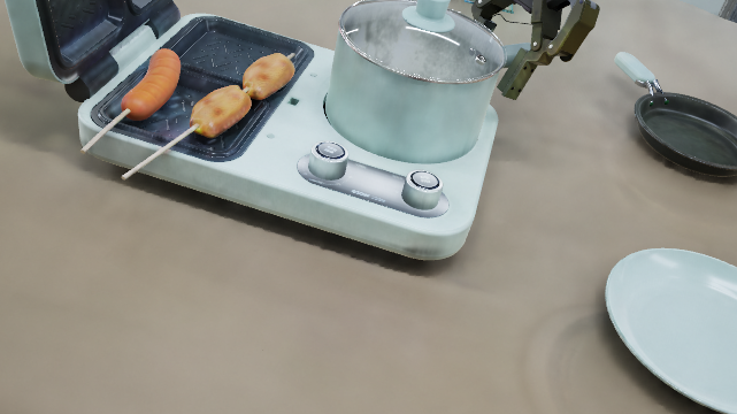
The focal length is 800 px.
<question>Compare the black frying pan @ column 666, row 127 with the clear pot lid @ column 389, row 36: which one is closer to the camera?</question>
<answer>The clear pot lid.</answer>
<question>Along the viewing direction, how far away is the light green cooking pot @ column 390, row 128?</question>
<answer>~71.5 centimetres.</answer>
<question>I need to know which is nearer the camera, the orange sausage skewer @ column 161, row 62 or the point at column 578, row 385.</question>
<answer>The point at column 578, row 385.</answer>
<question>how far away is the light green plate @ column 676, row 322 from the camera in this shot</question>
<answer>~70.3 centimetres.</answer>
